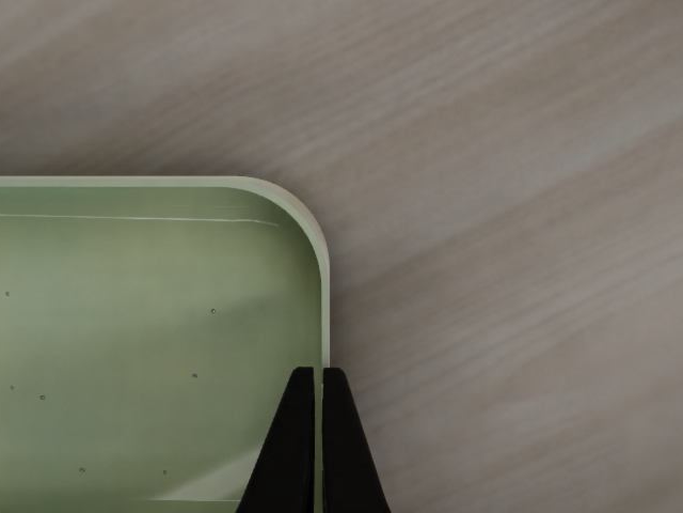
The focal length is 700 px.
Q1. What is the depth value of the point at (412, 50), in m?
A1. 0.15 m

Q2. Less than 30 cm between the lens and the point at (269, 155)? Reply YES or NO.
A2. YES

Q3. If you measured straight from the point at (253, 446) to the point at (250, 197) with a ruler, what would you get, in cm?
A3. 5 cm

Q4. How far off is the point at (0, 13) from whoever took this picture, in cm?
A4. 15 cm

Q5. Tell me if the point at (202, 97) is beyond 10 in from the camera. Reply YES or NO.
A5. NO

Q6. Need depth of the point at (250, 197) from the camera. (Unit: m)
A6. 0.14 m

